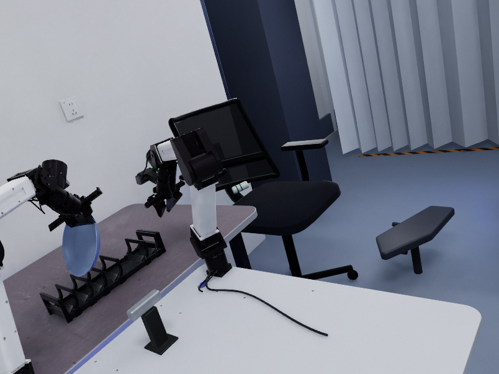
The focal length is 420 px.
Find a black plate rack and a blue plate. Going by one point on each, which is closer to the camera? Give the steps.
Black plate rack: pixel (64, 308), depth ≈ 118.1 cm
Blue plate: pixel (76, 257), depth ≈ 130.4 cm
Comparison: 118.1 < 130.4
Closer: black plate rack
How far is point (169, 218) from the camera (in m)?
1.739
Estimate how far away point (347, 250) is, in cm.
254.5
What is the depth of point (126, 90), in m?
2.117
